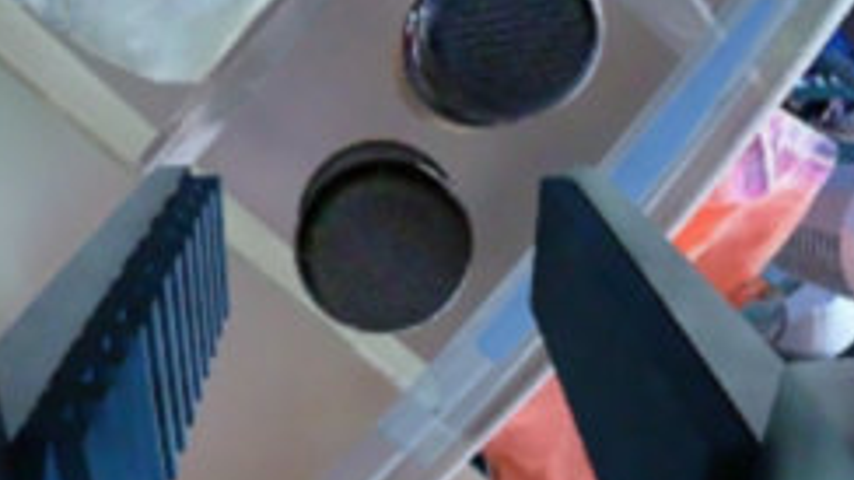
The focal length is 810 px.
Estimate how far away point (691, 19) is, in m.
0.125
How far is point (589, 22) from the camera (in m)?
0.086
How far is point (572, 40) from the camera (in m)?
0.086
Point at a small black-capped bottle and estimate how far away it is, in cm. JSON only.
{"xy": [362, 236], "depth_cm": 8.9}
